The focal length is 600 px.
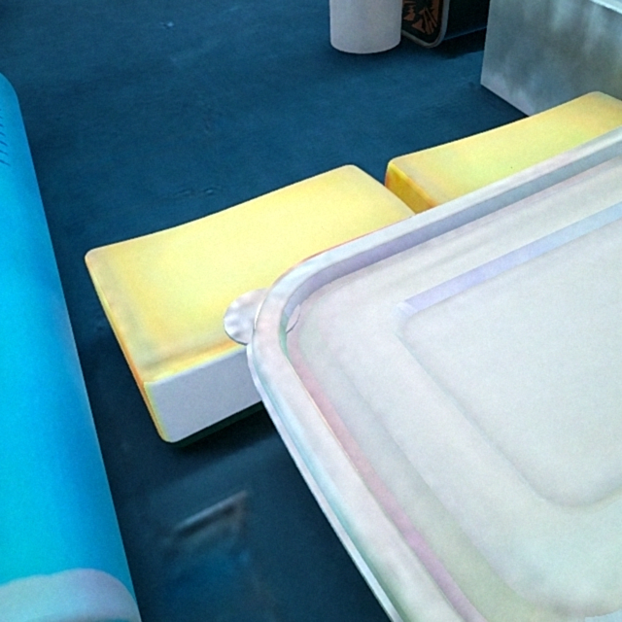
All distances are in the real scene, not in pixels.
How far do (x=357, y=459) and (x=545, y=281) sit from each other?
0.070m

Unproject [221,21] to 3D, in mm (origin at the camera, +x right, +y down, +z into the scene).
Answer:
(-66, -214, 445)

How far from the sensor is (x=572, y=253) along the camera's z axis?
0.162 meters

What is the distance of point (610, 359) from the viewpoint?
137 mm

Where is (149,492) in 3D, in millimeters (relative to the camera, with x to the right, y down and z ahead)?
(-49, 54, 181)

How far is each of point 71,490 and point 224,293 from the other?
0.242 ft

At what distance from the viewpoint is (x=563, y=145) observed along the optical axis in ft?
0.782

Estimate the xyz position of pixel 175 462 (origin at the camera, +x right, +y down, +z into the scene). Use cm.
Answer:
(-4.2, 4.7, 18.8)

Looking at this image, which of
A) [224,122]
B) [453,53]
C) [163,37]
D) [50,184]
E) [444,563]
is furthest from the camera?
[163,37]

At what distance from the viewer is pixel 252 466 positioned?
18.5 centimetres

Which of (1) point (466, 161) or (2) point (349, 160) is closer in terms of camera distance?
(1) point (466, 161)

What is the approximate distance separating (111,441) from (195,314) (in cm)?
5.2

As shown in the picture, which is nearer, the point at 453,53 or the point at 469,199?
the point at 469,199

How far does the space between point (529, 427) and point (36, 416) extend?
4.64 inches

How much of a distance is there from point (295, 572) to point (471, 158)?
0.162 meters

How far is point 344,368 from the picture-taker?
13.8cm

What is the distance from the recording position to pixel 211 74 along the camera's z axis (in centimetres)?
38.2

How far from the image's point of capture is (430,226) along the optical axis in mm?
173

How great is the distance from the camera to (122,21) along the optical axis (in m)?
0.455

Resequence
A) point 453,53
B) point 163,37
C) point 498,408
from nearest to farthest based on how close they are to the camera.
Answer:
point 498,408 < point 453,53 < point 163,37

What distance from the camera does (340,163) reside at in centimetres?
30.2

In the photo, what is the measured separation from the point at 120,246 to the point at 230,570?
11.1cm

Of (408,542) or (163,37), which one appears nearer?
(408,542)
